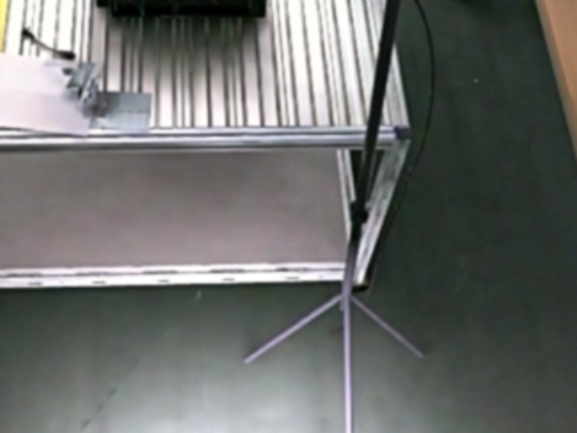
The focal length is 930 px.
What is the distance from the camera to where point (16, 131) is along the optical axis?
6.721 ft

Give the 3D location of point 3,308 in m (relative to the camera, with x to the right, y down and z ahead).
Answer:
(-0.840, 0.272, 2.723)

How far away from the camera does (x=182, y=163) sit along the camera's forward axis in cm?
285.4

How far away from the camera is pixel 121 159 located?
2843 millimetres

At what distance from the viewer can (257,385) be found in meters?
2.675

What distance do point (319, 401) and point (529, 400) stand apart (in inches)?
24.12

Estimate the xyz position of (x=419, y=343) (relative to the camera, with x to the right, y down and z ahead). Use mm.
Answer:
(387, 377, 2785)

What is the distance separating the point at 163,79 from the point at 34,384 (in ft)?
3.323

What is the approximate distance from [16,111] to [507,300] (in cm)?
160.0

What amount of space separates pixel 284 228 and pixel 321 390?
0.481 m

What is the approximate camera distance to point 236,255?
271.1cm

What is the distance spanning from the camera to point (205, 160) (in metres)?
2.867

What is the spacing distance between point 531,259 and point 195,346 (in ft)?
3.588

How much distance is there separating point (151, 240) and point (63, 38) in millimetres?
730

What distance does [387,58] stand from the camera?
63.63 inches

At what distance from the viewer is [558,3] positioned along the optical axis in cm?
248.1

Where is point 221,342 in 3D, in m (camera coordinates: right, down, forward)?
(-0.197, 0.368, 2.731)

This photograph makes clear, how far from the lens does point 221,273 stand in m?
2.676
